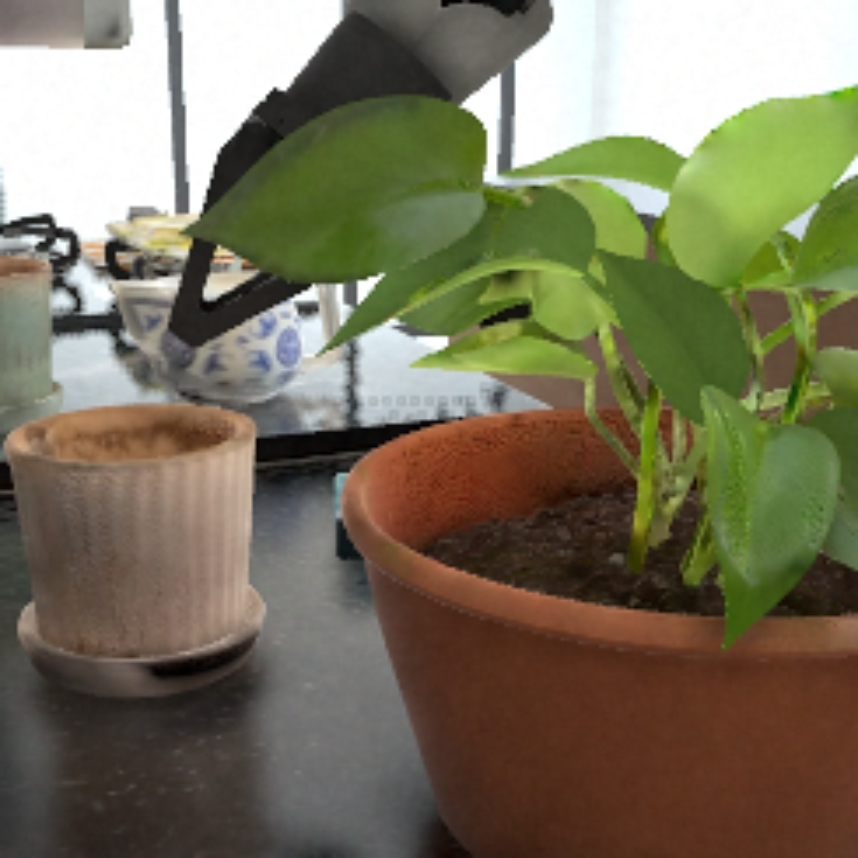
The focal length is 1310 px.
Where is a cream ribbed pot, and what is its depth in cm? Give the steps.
Position in the image: (169, 506)
Endpoints: (24, 556), (248, 543)
Size in the image = √((248 − 24)² + (556 − 543)²) = 224 px
True size ≈ 8.8 cm
Depth = focal length × true size ÷ size in the image = 1310 × 8.8 ÷ 224 = 51.5 cm
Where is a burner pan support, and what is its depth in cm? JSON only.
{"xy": [40, 232], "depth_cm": 135.5}
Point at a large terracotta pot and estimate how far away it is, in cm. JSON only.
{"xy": [667, 618], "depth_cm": 31.6}
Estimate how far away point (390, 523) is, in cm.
45.4
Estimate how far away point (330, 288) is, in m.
0.920
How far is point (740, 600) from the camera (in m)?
0.305
